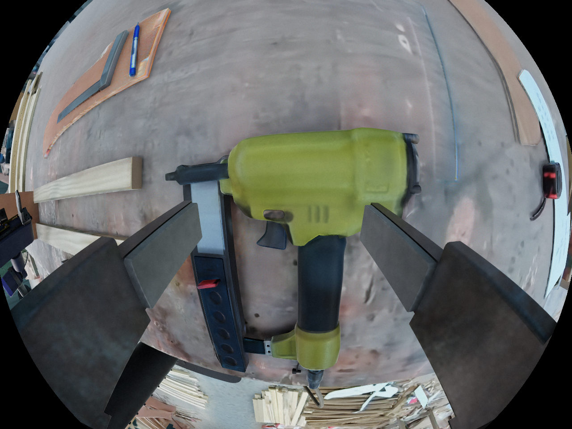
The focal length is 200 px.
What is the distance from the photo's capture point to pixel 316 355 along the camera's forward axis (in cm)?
18.4

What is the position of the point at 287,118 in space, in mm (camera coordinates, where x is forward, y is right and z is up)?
(200, 2, 103)

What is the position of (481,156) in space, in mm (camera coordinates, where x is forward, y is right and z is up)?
(172, 266, 78)

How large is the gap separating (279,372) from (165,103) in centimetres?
43.1

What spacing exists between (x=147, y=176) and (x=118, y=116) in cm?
14.2

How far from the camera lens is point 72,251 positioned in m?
0.260

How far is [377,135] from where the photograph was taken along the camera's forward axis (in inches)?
5.26

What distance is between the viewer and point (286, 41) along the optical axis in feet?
0.610

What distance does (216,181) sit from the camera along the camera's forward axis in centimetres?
18.3

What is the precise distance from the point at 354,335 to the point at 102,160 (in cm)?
48.4

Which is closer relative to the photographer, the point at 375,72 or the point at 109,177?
the point at 375,72

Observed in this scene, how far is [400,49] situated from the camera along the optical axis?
169mm

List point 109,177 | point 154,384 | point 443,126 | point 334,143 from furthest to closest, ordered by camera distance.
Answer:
point 154,384 → point 109,177 → point 443,126 → point 334,143

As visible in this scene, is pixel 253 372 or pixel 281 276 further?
pixel 253 372

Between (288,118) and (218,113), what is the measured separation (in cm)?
8.4

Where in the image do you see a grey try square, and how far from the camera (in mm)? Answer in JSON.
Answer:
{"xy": [103, 83], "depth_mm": 195}

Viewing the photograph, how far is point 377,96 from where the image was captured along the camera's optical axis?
184mm

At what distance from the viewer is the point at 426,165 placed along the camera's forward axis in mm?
187
